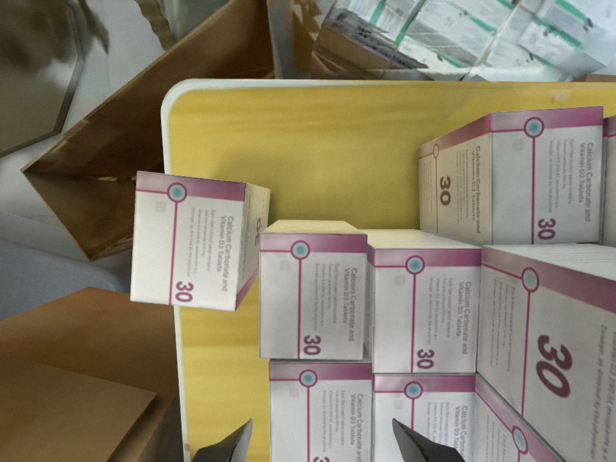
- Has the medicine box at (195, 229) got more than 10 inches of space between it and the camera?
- No.
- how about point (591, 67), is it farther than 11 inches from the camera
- Yes.
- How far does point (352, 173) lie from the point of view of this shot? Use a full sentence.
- Along the camera's viewing axis, point (352, 173) is 9.3 inches out.
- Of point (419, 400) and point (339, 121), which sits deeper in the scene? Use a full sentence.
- Of point (419, 400) and point (339, 121), the one sitting further away is point (339, 121).
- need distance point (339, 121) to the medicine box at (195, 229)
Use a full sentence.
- The distance of point (339, 121) from the medicine box at (195, 229) is about 5.5 inches.
